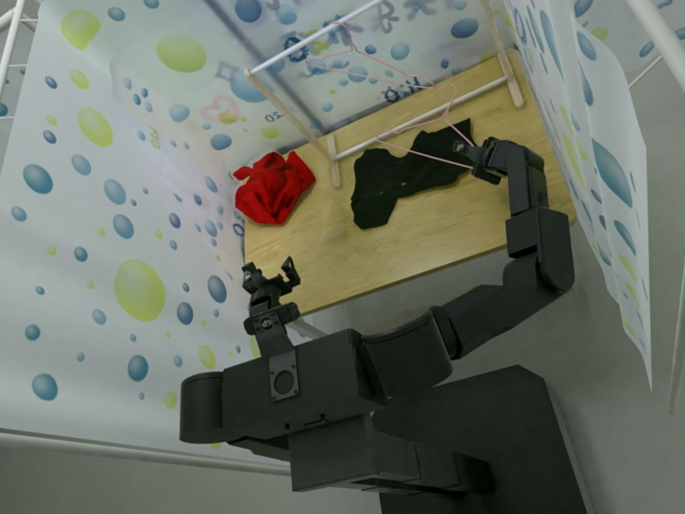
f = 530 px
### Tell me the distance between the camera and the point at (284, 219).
1.71 m.

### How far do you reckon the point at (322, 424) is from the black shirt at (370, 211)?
0.76 m.

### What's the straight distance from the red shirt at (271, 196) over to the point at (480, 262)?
0.93 m.

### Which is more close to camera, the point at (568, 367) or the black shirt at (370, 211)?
The black shirt at (370, 211).

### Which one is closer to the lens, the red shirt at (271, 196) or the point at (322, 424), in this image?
The point at (322, 424).

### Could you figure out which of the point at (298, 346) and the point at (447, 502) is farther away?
The point at (447, 502).

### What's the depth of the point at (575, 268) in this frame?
1.65 m.

